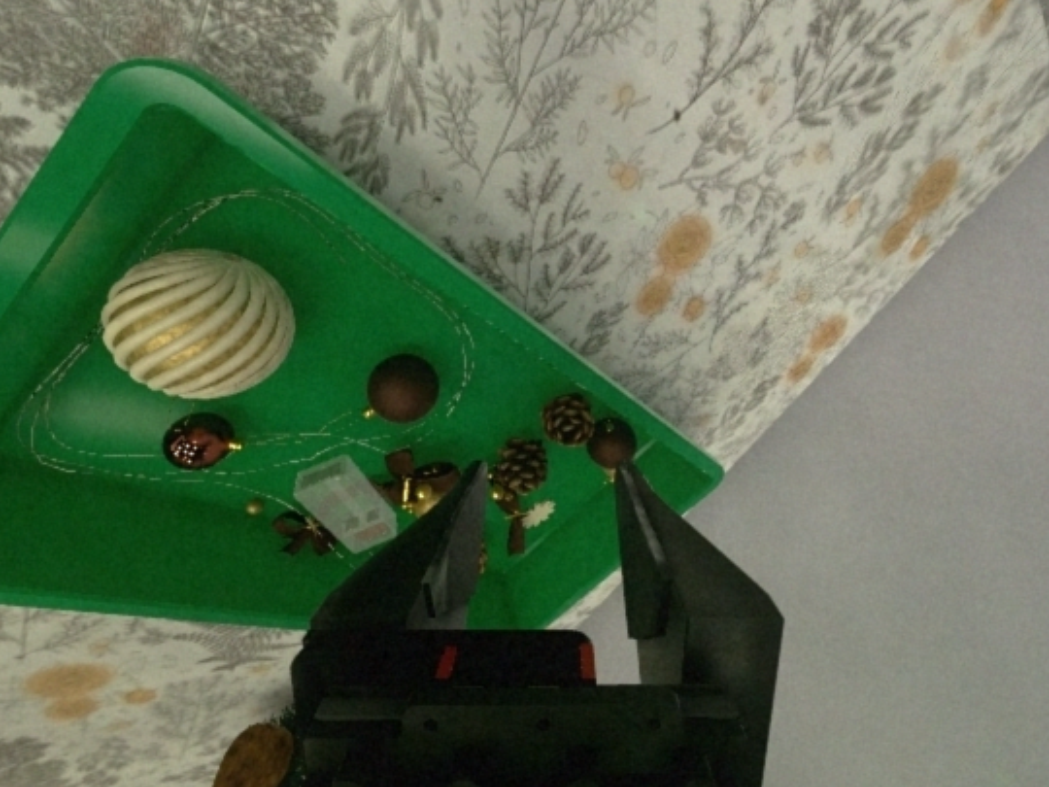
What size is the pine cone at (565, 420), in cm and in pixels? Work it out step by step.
True size: about 3.8 cm
Edge pixels: (542, 424), (594, 417)
Size in the image = sqrt((594 - 542)^2 + (424 - 417)^2) = 52 px
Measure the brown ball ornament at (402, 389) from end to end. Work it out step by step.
True size: about 3.9 cm
Edge pixels: (367, 380), (438, 399)
Size in the image = sqrt((438 - 367)^2 + (399 - 380)^2) = 73 px
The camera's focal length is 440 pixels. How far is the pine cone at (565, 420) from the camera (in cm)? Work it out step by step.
Depth = focal length * true size / size in the image = 440 * 3.8 / 52 = 32.2 cm
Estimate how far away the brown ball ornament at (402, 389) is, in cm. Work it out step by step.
Depth = focal length * true size / size in the image = 440 * 3.9 / 73 = 23.5 cm
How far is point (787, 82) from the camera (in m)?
0.253
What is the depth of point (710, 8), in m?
0.218
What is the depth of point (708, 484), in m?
0.349
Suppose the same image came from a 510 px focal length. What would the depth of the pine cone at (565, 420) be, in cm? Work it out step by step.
Depth = focal length * true size / size in the image = 510 * 3.8 / 52 = 37.3 cm
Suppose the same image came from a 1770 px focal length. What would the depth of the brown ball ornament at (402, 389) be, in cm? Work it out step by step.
Depth = focal length * true size / size in the image = 1770 * 3.9 / 73 = 94.6 cm
